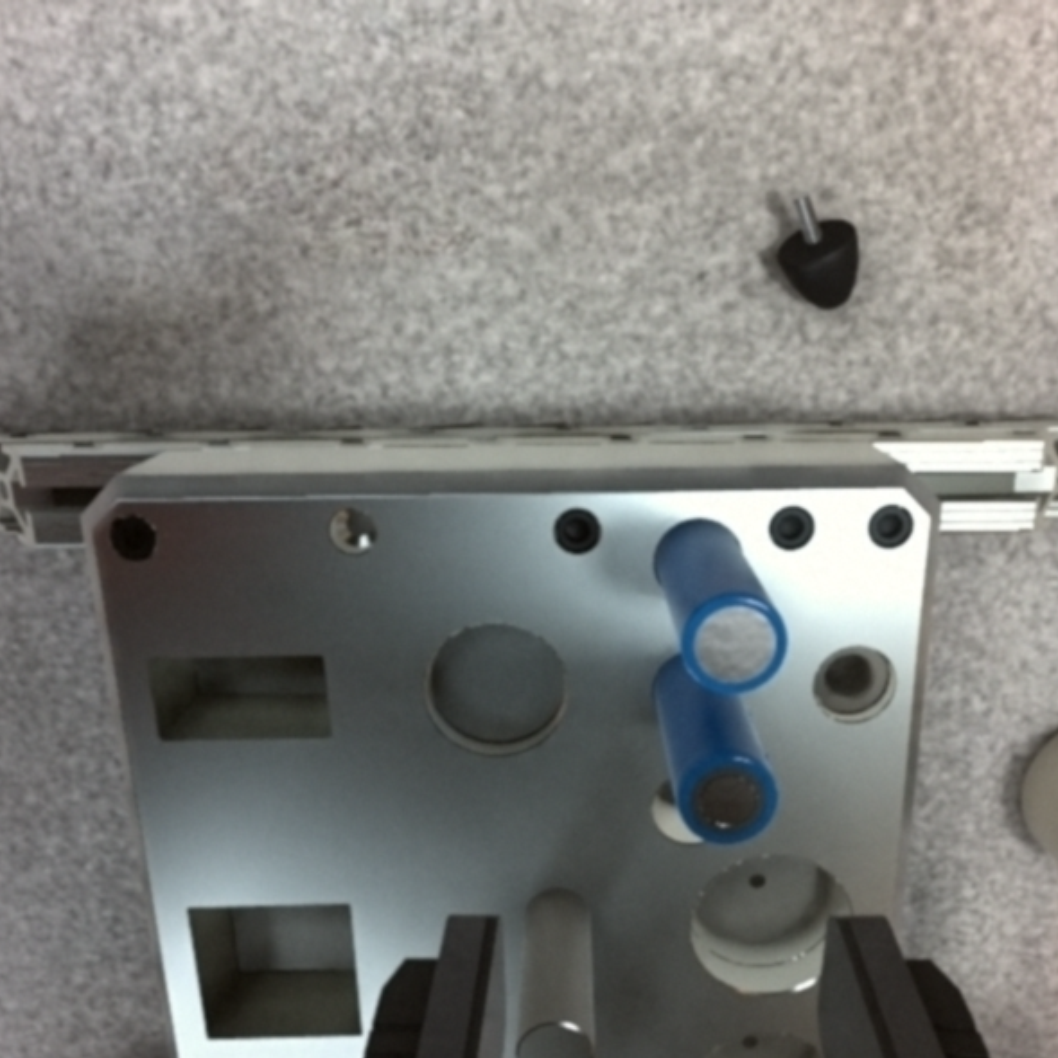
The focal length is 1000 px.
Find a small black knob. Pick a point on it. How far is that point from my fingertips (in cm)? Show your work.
Where the fingertips would meet: at (665, 994), depth: about 13.0 cm
Small black knob: at (818, 266), depth: about 23.9 cm
Forward = object depth - fingertip depth = 23.9 - 13.0 = 10.9 cm
Right of the fingertips: about 4.4 cm
Down from the fingertips: about -12.8 cm
Total distance = sqrt(forward^2 + right^2 + down^2) = sqrt(10.9^2 + 4.4^2 + (-12.8)^2) = 17.4 cm
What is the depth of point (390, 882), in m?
0.23
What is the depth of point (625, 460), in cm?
22.0
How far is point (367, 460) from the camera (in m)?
0.22
